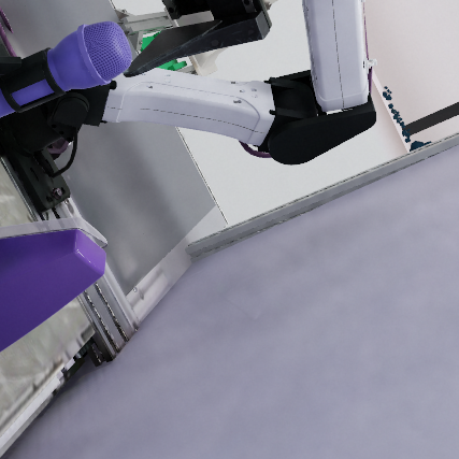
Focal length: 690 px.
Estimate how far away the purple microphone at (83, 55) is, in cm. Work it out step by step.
True size ≈ 6.6 cm
Endpoints: (48, 63), (129, 47)
Size in the image = sqrt((129 - 48)^2 + (63 - 47)^2) = 83 px
Distance = focal length * true size / size in the image = 690 * 6.6 / 83 = 54.9 cm
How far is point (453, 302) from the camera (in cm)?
51.8
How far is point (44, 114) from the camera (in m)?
0.806
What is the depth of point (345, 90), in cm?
76.5
